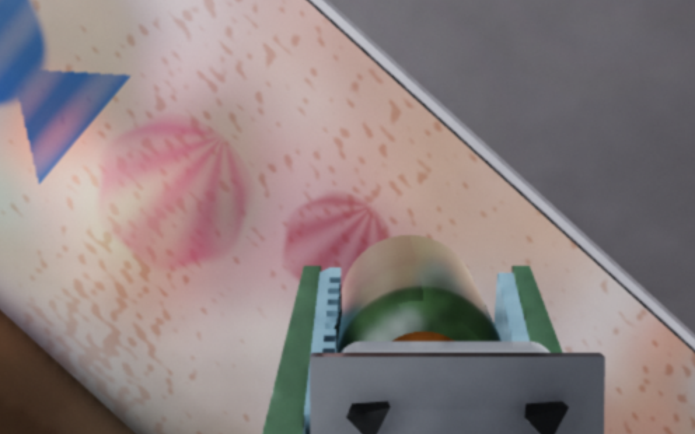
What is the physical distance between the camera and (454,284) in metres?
0.181

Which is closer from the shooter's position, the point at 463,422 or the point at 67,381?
the point at 463,422

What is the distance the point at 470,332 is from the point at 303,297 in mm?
32

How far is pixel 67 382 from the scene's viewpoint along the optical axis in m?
0.304

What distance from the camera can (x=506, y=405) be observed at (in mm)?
89

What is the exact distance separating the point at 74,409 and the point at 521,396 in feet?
0.762

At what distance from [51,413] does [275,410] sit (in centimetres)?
15.4

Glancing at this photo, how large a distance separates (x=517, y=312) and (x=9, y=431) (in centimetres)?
15.3

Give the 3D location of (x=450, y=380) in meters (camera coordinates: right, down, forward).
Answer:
(0.009, 0.015, 0.089)

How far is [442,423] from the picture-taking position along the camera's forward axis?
0.089m

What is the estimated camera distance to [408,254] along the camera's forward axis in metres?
0.202

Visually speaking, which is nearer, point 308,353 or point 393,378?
point 393,378

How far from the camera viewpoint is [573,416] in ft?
0.290

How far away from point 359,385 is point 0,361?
221 millimetres

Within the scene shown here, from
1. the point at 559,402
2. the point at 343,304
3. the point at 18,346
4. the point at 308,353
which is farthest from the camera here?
the point at 18,346

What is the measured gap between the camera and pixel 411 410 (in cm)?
8.9

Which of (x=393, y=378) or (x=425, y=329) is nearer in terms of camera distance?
(x=393, y=378)

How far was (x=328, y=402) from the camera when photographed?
0.089 m

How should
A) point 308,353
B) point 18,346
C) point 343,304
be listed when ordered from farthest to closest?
point 18,346 > point 343,304 > point 308,353

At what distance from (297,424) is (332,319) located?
30 mm

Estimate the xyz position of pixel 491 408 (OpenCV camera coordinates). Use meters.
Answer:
(0.013, 0.018, 0.089)

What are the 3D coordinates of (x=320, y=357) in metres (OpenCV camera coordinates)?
(-0.002, 0.013, 0.089)

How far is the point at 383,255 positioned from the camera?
0.679ft
